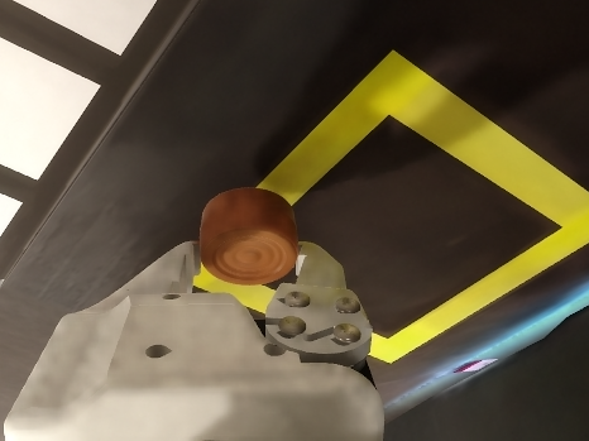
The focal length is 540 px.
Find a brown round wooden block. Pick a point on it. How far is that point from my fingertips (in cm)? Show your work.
Where the fingertips would meet: at (241, 247), depth: about 19.0 cm
Brown round wooden block: at (230, 238), depth: about 16.9 cm
Ahead = object depth - fingertip depth = 16.9 - 19.0 = -2.1 cm
Right of the fingertips: about -0.3 cm
Down from the fingertips: about -0.6 cm
Straight-line distance = sqrt(ahead^2 + right^2 + down^2) = sqrt((-2.1)^2 + (-0.3)^2 + (-0.6)^2) = 2.2 cm
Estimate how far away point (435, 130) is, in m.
0.188
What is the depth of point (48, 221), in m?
0.219
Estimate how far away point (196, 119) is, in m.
0.185
